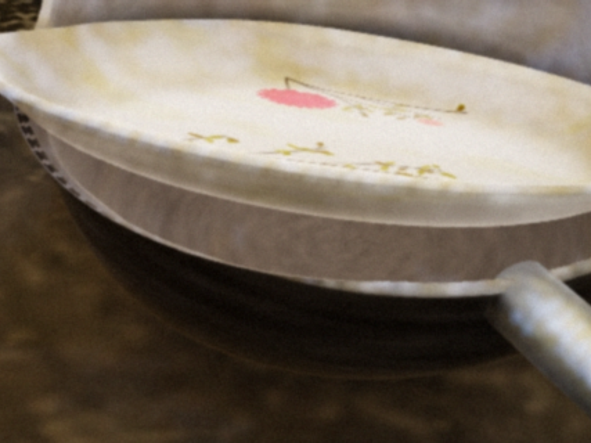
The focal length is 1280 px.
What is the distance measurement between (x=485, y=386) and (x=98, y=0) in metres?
0.169

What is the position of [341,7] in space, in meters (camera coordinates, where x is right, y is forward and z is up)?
(0.016, 0.460, 0.077)

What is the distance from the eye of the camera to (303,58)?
1.455ft

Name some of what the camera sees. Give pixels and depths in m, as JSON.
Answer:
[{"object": "white flowered pan", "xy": [234, 133], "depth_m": 0.353}]

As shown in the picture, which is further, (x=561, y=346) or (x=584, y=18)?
(x=584, y=18)

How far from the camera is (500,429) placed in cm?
35.4

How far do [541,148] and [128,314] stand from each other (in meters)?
0.136

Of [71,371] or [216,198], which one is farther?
[216,198]

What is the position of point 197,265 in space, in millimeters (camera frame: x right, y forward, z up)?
(-23, 301, -10)

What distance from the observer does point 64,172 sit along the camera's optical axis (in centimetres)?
32.6

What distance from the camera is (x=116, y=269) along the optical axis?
335mm

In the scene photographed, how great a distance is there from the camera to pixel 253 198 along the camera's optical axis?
0.284 m

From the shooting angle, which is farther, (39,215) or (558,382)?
(39,215)

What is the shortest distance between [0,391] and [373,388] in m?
0.106

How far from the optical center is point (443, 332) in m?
0.306

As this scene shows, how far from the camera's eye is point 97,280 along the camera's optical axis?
40.4cm

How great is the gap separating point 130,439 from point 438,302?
10.3 cm

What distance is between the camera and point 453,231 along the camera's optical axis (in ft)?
1.392
